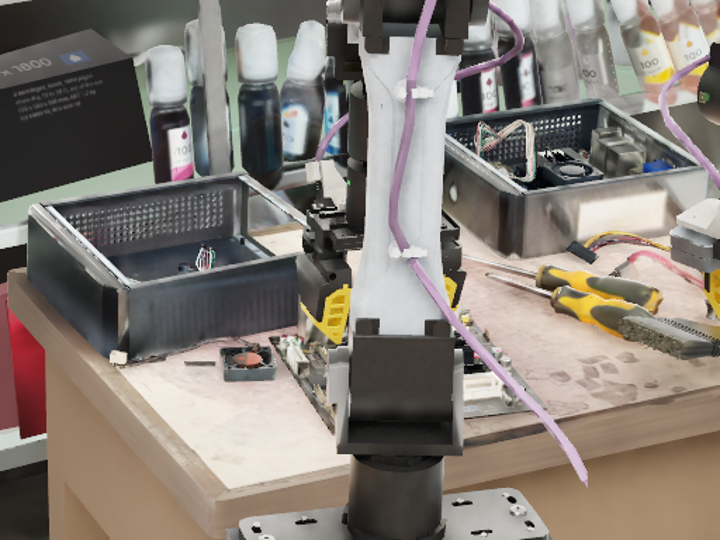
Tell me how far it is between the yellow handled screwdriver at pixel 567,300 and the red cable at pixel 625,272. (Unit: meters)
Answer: Around 0.09 m.
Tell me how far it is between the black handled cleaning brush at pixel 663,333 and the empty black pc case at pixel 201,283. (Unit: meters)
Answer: Around 0.36 m.
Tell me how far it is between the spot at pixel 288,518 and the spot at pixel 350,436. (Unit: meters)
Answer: Around 0.08 m.
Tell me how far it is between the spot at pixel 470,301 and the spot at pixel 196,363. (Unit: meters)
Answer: Around 0.26 m.
